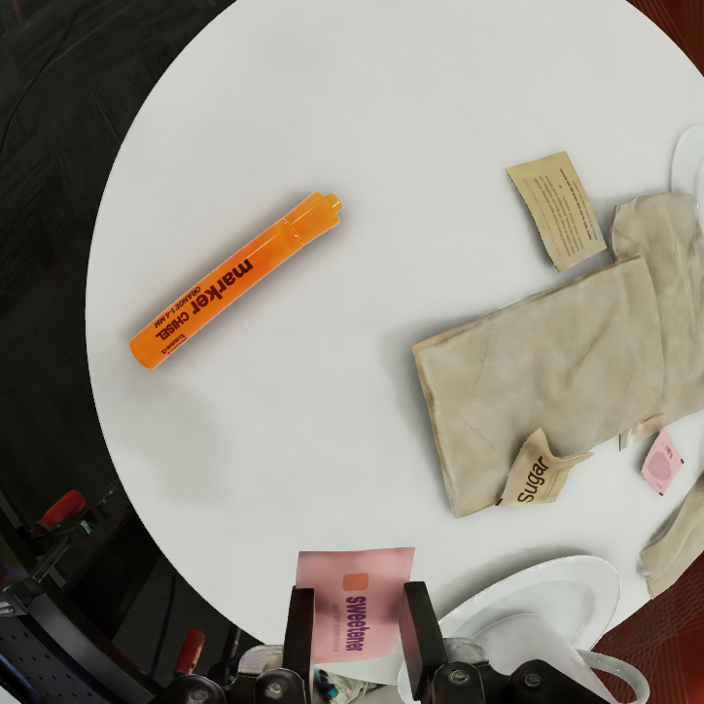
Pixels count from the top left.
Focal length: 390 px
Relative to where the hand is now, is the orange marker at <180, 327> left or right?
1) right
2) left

2

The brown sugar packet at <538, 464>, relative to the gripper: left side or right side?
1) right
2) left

1

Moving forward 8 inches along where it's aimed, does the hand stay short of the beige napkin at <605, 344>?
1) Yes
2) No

2

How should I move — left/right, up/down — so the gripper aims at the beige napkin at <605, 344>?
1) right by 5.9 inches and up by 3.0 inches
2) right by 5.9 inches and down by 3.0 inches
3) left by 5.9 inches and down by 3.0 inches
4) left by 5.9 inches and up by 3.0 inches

1

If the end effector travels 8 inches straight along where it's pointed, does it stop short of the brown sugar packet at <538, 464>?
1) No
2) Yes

1

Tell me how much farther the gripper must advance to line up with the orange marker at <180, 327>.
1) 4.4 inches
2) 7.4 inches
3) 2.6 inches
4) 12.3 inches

3

